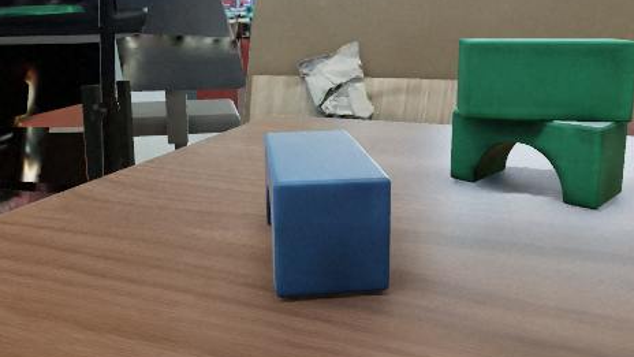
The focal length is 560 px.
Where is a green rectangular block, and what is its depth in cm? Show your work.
Pixel: (595, 74)
Edges: (547, 38), (547, 120)
Size in the image = 120 - 38 = 82 px
Actual size ≈ 3.0 cm
Distance = focal length × actual size / size in the image = 560 × 3.0 / 82 = 20.5 cm
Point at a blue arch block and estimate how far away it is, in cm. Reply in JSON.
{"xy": [331, 240], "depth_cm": 13.5}
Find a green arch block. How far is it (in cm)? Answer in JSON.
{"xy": [592, 168], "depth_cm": 19.7}
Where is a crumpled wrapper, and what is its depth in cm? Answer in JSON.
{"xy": [324, 88], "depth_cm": 40.4}
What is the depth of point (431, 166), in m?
0.261
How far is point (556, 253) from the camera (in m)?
0.164
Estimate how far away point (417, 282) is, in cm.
14.6
